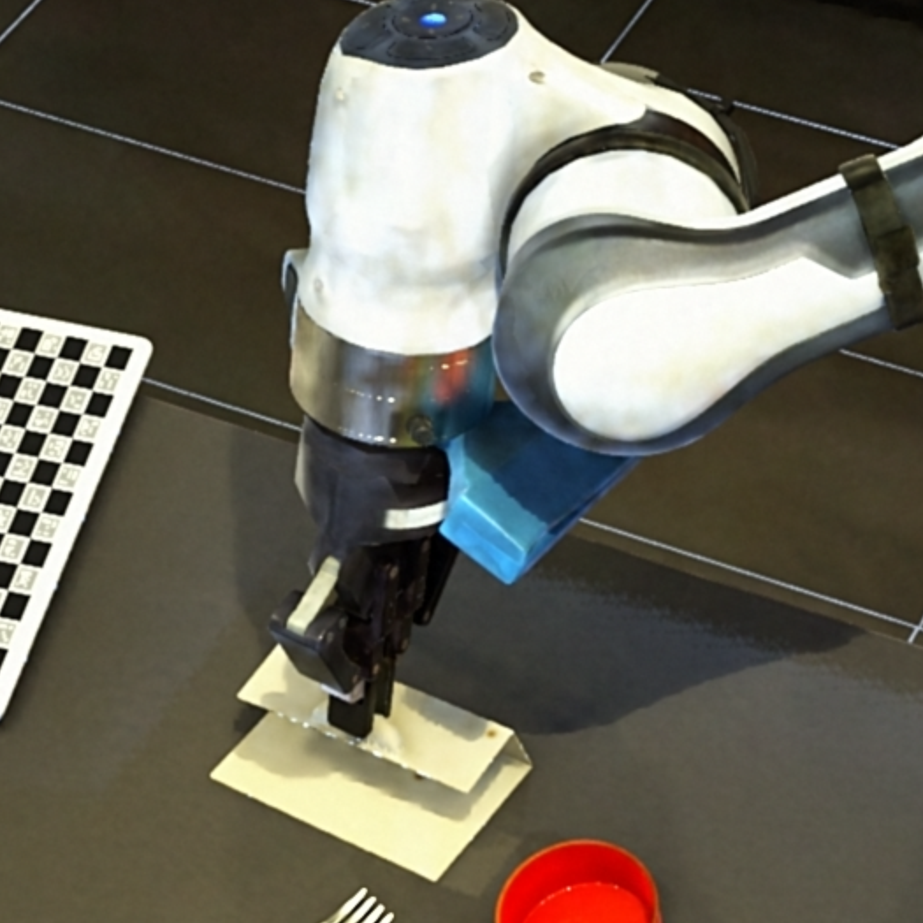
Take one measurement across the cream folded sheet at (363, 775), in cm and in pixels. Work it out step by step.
Actual size: about 7.8 cm
Opposite edges: (336, 836), (405, 685)
Size in pixels = sqrt((405 - 336)^2 + (836 - 685)^2) = 166 px
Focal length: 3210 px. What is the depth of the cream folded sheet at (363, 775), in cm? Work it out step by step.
Distance from the camera = focal length * actual size / size in pixels = 3210 * 7.8 / 166 = 150.8 cm
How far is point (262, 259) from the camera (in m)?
3.17
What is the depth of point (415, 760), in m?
1.48
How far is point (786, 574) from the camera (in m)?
2.87
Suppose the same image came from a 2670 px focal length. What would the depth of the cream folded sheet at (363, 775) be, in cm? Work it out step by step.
Distance from the camera = focal length * actual size / size in pixels = 2670 * 7.8 / 166 = 125.5 cm
